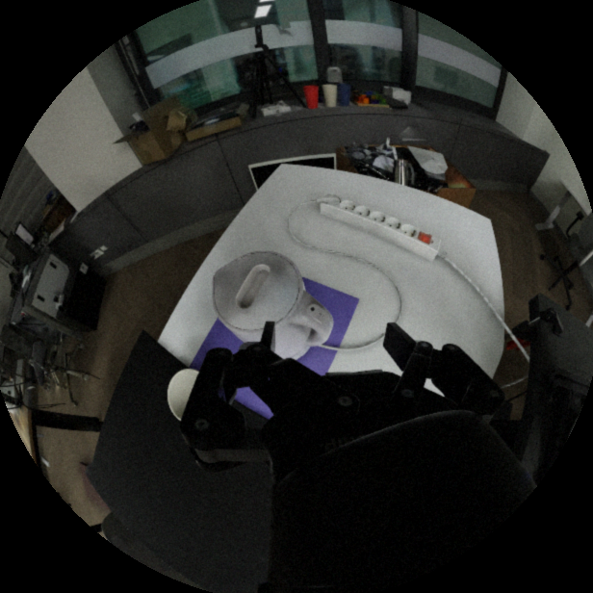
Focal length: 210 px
1. Find the depth of the steel flask at <399, 179>. Answer in a sentence.
The camera depth at the steel flask at <399, 179> is 94.2 cm.
2. Find the distance between the white electric kettle at <295, 313> and the camera. Answer in a sentence.
The range from the camera to the white electric kettle at <295, 313> is 24.7 cm.
3. Please tell me the depth of the flat carton at <196, 134> as seen from the camera. Answer in a sentence.
The camera is separated from the flat carton at <196, 134> by 89.3 cm.
4. distance from camera to the spot at pixel <137, 450>? Answer in a sentence.
The range from the camera to the spot at pixel <137, 450> is 31.5 cm.
5. What depth would a depth sensor at the camera report for the white power strip at <387, 229>? Answer in a sentence.
The camera sees the white power strip at <387, 229> at a depth of 45.9 cm.
6. How far off is the spot at pixel <147, 270> from whoever took this picture? Answer in a sentence.
Along the camera's viewing axis, the spot at pixel <147, 270> is 155.7 cm out.
7. Report the point-to-point distance between the spot at pixel <329, 255> and the white power strip at <387, 229>. Reply in plain English.
Straight-line distance, the spot at pixel <329, 255> to the white power strip at <387, 229>: 15.5 cm.
